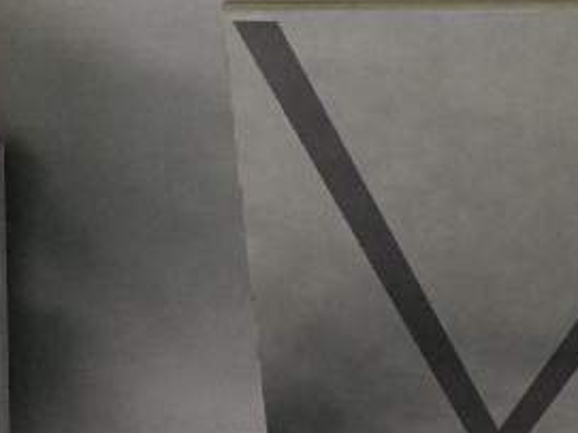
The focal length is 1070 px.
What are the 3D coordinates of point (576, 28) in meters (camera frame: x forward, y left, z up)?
(0.093, -0.026, 0.017)

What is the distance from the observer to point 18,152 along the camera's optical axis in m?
0.217

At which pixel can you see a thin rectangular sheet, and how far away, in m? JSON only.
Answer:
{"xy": [542, 214], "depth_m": 0.108}

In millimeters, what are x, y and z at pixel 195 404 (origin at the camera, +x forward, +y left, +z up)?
(263, 22, -44)

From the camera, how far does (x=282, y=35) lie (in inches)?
3.78

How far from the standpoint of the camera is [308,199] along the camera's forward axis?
108 millimetres

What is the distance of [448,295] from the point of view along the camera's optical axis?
116 mm

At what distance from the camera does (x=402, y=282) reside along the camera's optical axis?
115 mm

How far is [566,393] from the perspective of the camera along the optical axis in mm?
125

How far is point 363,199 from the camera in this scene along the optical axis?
0.354ft

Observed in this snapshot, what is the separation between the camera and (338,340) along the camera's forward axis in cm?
12.2
